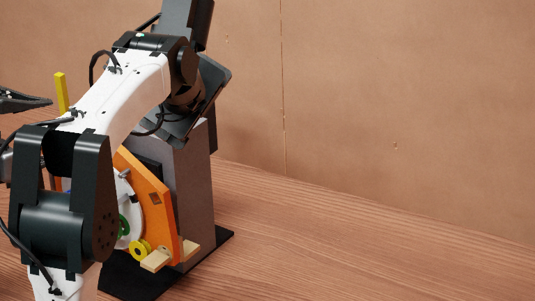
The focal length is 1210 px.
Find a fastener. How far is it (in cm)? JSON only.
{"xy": [153, 263], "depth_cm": 165.7}
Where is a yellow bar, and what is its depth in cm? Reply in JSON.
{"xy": [60, 86], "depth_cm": 167.3}
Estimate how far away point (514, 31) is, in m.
1.640
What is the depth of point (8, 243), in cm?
184.4
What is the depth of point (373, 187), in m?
1.895
